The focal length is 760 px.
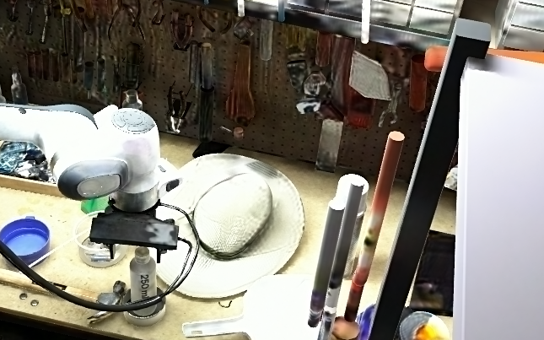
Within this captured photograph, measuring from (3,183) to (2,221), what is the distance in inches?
4.16

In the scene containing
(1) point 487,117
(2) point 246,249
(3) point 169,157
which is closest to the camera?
(1) point 487,117

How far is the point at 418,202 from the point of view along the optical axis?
81.5 centimetres

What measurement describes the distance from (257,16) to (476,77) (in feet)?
2.72

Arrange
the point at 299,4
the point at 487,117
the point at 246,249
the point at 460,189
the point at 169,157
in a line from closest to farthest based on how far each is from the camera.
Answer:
the point at 460,189
the point at 487,117
the point at 299,4
the point at 246,249
the point at 169,157

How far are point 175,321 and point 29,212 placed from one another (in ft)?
1.49

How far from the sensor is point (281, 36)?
1.72 meters

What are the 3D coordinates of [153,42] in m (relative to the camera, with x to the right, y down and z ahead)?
(-0.282, -0.302, 1.807)

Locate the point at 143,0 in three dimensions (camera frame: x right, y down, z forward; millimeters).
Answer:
(-292, -387, 1733)

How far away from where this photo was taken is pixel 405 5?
4.472 ft

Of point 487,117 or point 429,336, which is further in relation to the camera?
point 429,336

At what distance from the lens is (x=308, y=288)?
5.373ft

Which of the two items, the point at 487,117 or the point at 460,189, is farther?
the point at 487,117

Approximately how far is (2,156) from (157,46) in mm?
447

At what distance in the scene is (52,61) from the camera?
1.88 meters

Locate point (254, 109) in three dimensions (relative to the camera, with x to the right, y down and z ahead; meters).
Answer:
(-0.043, -0.148, 1.852)

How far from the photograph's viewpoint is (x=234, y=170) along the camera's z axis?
1.76 metres

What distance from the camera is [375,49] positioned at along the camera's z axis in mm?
1691

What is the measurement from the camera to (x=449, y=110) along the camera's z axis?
72.9 cm

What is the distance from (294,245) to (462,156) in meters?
1.11

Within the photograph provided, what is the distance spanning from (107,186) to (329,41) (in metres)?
0.66

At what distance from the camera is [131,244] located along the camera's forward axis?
1300 mm

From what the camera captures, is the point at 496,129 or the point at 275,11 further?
the point at 275,11
